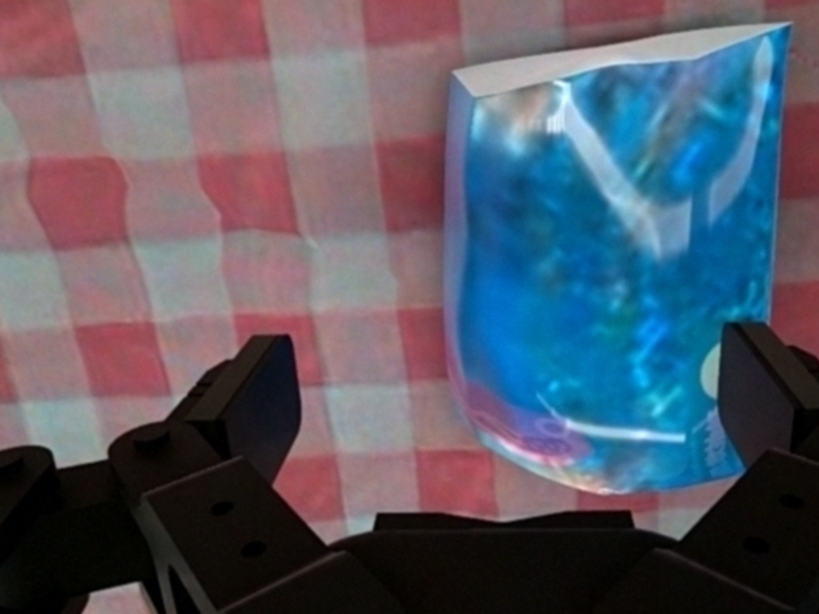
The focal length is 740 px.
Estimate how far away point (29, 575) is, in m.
0.10
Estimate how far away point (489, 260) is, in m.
0.22
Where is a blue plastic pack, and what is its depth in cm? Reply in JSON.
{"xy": [614, 290], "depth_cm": 19.7}
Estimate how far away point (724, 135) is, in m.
0.19
